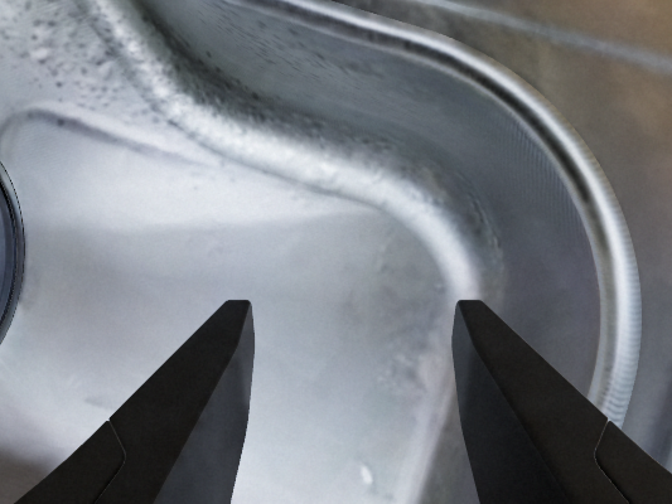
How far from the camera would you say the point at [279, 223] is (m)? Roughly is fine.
0.40
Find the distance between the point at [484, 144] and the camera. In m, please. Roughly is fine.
0.28
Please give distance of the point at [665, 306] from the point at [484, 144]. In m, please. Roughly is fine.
0.10
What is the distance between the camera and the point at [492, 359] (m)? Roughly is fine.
0.09
